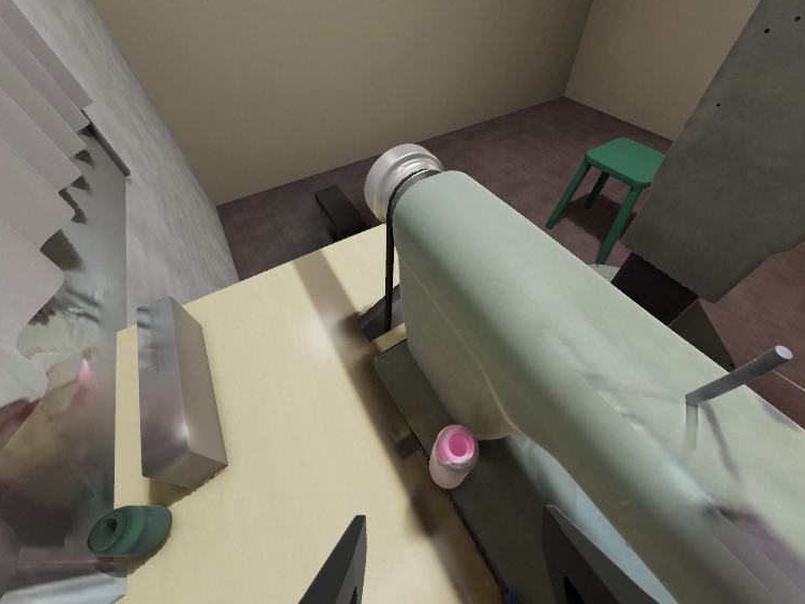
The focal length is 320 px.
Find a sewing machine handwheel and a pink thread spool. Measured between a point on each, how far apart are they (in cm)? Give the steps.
Sewing machine handwheel: pixel (397, 161), depth ~ 28.5 cm
Pink thread spool: pixel (455, 458), depth ~ 21.9 cm
Gap in the image plane ~ 23.1 cm
Depth gap = 28.5 - 21.9 = 6.6 cm
Total distance = sqrt(gap in the image plane**2 + depth gap**2) = sqrt(23.1**2 + 6.6**2) = 24.0 cm
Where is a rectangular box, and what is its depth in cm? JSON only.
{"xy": [176, 458], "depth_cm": 26.0}
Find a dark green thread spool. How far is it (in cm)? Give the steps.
Pixel: (112, 528)
Edge pixels: (129, 505), (129, 556)
Apparent size = 556 - 505 = 51 px
True size ~ 3.9 cm
Depth = focal length * true size / apparent size = 320 * 3.9 / 51 = 24.5 cm
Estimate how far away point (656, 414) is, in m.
0.138
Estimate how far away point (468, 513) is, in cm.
28.9
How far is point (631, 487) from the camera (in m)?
0.137
